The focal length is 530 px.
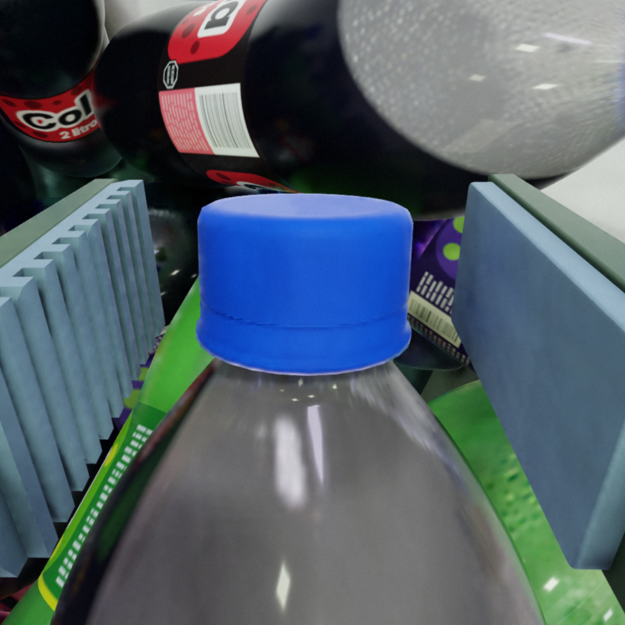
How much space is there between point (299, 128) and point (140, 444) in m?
0.13

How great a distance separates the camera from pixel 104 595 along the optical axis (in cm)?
7.0

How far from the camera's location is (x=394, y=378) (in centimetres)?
7.7

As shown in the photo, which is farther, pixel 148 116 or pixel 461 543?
pixel 148 116

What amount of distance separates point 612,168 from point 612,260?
0.24 meters

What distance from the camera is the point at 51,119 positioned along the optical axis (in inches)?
13.21

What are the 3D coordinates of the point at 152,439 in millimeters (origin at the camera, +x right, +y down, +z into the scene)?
(-25, 20, 81)

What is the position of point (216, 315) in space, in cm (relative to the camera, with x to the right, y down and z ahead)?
(-1.2, 0.0, 6.8)

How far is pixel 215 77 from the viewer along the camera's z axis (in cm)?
21.4

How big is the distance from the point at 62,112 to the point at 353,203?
0.33 meters

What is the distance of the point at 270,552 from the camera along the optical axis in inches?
2.44

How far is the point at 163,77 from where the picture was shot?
0.24 metres

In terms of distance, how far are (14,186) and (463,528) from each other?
0.44 metres

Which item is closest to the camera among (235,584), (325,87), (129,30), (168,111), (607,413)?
(607,413)

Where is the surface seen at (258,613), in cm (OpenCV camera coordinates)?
(-0.6, 3.4, 6.0)

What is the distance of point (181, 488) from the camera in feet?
0.23

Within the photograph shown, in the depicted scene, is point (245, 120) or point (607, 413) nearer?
point (607, 413)

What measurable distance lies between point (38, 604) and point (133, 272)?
0.534 ft

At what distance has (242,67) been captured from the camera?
0.20 m

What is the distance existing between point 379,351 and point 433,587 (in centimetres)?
2.9

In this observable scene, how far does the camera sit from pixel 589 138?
0.14 metres

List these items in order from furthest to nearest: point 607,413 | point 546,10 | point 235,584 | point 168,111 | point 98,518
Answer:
point 168,111 → point 546,10 → point 98,518 → point 235,584 → point 607,413

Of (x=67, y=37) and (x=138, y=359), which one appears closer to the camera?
(x=138, y=359)
